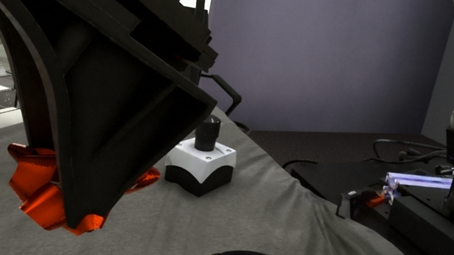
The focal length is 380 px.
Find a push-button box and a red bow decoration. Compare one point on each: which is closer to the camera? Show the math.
Push-button box: at (204, 161), depth ≈ 52.8 cm
Red bow decoration: at (29, 188), depth ≈ 16.0 cm
Comparison: 16.0 < 52.8
Closer to the camera: red bow decoration
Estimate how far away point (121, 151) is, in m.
0.16
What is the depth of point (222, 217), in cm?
49.9
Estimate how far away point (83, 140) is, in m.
0.15
